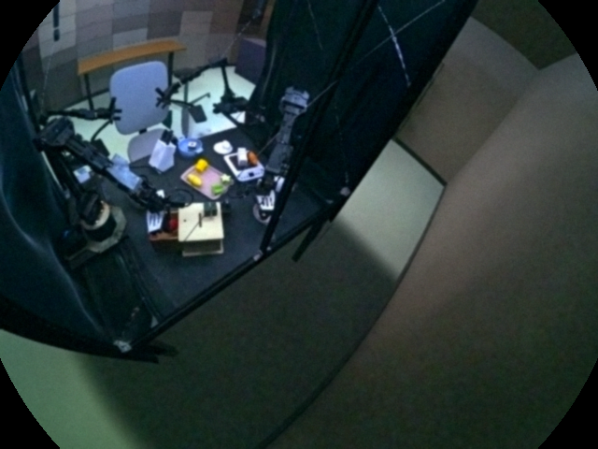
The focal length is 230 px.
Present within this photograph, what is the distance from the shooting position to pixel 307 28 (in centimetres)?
81.6

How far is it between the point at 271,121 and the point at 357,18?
115.0cm

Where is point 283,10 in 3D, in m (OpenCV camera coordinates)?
(-0.085, -1.180, 0.849)

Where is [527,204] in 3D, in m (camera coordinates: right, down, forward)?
(1.161, -0.102, 0.722)

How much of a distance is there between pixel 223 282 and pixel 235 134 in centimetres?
87.4

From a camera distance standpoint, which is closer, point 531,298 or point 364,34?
point 531,298

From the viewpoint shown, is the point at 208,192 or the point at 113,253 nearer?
the point at 113,253

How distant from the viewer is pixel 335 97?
1.032m

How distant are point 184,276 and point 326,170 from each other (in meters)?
0.892

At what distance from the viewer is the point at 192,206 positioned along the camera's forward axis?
721mm

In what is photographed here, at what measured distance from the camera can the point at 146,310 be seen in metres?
0.572

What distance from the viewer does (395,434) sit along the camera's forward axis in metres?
0.440

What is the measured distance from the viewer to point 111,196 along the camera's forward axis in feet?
2.392

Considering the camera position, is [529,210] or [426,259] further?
[426,259]

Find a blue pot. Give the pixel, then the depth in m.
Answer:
(193, 154), 0.964 m

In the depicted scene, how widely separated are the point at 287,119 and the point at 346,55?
501mm

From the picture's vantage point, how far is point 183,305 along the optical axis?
613 mm

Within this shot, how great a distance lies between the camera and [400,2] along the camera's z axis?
1.681 feet
